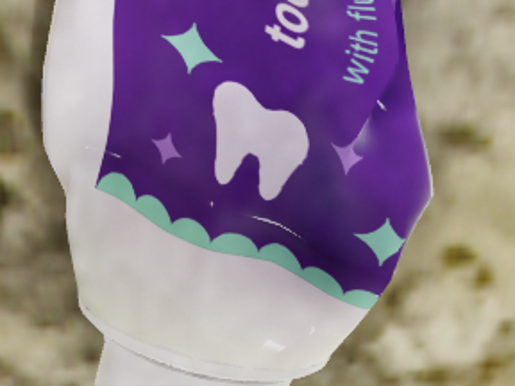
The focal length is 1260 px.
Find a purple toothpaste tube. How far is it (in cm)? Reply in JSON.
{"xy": [295, 142], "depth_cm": 13.8}
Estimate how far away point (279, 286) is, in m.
0.144
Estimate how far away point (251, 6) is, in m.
0.128
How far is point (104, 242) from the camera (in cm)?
14.9
